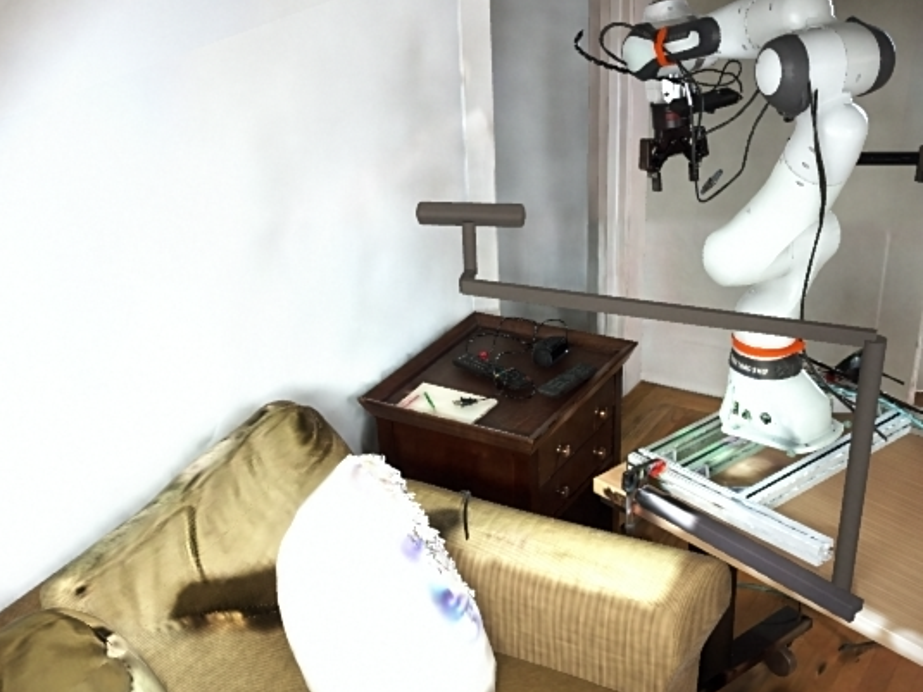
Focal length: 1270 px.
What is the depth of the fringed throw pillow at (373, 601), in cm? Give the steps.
True size ≈ 30.4 cm
Opposite edges: (289, 644), (453, 562)
Apparent size = sqrt((453 - 289)^2 + (644 - 562)^2) = 183 px
Depth = focal length * true size / apparent size = 1270 * 30.4 / 183 = 211.0 cm
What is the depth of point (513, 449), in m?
2.593
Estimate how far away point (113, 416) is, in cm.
220.0
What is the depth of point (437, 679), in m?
2.091
